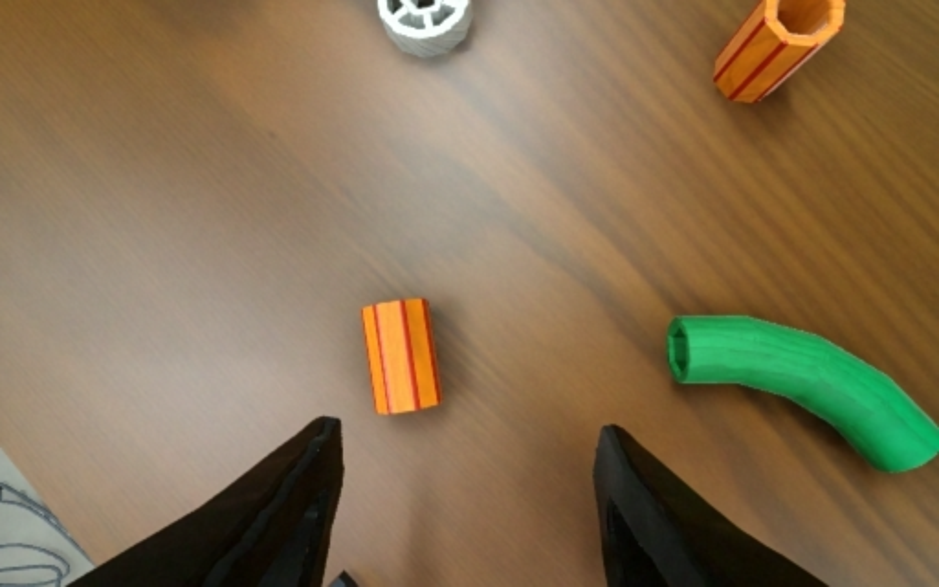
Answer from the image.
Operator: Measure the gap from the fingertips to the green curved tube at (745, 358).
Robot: My estimate: 9.4 cm.
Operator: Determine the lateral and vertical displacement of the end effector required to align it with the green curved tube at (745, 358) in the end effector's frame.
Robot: The in-plane displacement from the gripper axis to the green curved tube at (745, 358) amounts to 8.0 cm to the right and 1.0 cm down.
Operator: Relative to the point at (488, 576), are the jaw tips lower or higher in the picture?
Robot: The jaw tips are higher in the picture.
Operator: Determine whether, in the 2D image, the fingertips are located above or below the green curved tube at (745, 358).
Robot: In the 2D image, the fingertips are below the green curved tube at (745, 358).
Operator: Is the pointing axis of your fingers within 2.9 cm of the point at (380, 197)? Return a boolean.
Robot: False
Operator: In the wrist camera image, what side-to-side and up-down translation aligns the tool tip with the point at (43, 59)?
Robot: Jog 16.8 cm to the left and 6.6 cm up.
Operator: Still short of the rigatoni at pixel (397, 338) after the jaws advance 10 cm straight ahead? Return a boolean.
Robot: False
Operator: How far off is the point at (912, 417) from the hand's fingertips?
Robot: Approximately 13.3 cm.
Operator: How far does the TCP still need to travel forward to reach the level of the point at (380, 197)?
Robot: About 10.0 cm.
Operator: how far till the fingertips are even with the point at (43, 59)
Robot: Still 13.6 cm.
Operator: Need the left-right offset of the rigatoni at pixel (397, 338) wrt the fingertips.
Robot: Probably 2.3 cm to the left.
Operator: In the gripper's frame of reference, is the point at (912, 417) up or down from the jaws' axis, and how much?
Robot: In the gripper frame, the vertical correction needed to align with the point at (912, 417) is 2.3 cm down.
